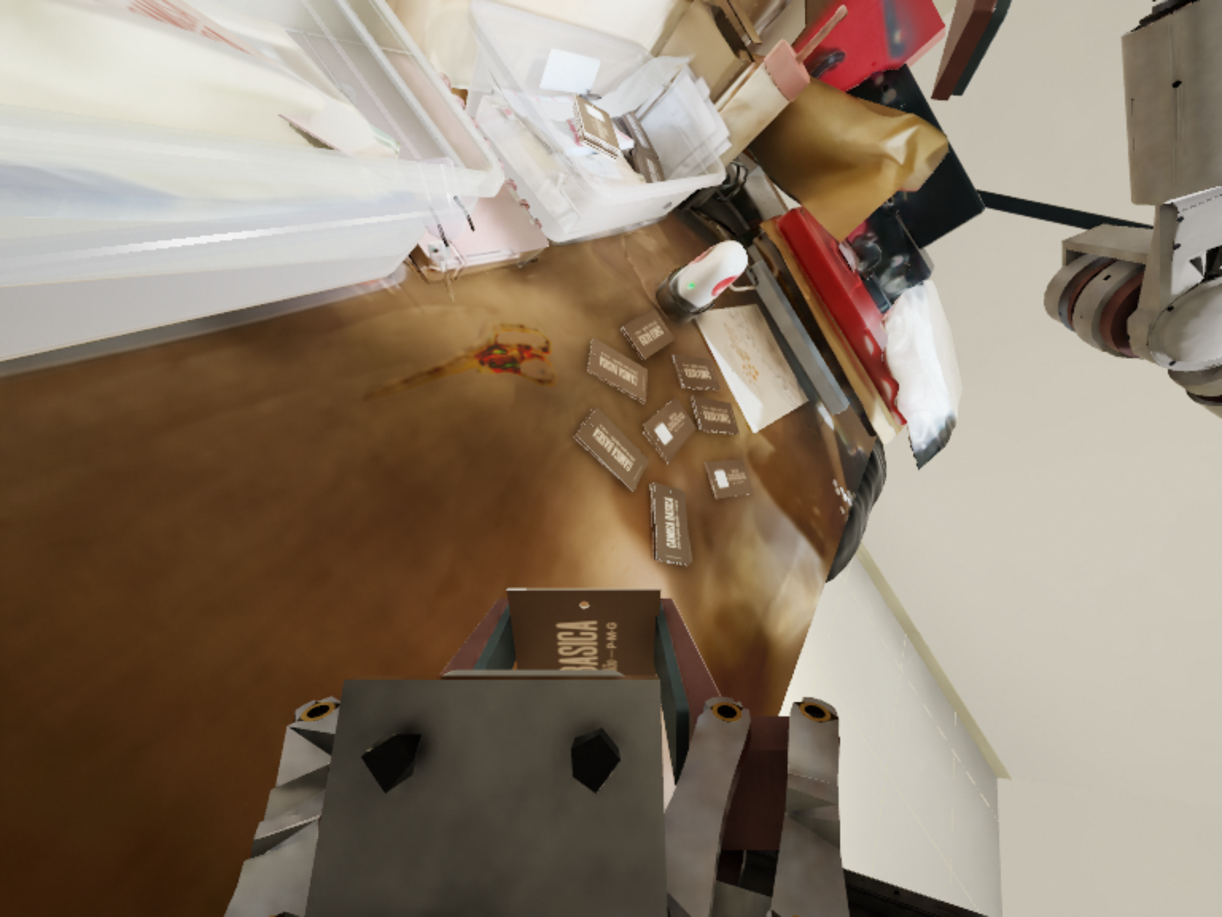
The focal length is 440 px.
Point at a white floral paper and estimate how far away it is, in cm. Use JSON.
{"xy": [734, 339], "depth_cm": 75.2}
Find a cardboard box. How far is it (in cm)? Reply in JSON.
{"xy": [710, 31], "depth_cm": 62.3}
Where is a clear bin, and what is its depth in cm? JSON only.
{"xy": [61, 255], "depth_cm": 17.7}
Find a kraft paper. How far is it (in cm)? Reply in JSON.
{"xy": [831, 139], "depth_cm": 71.9}
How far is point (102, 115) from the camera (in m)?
0.20
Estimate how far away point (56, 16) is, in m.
0.19
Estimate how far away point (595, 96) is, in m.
0.65
